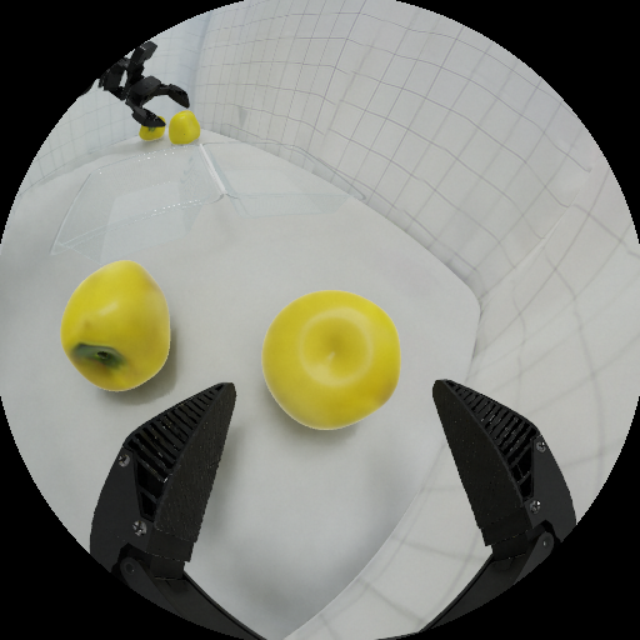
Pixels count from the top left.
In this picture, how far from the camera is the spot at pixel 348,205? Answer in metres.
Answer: I'd say 0.330 m.
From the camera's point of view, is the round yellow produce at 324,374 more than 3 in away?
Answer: Yes
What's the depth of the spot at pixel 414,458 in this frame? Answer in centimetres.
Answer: 14.9 cm from the camera.
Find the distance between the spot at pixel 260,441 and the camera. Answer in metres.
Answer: Depth: 0.130 m.
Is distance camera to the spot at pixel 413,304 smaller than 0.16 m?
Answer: No
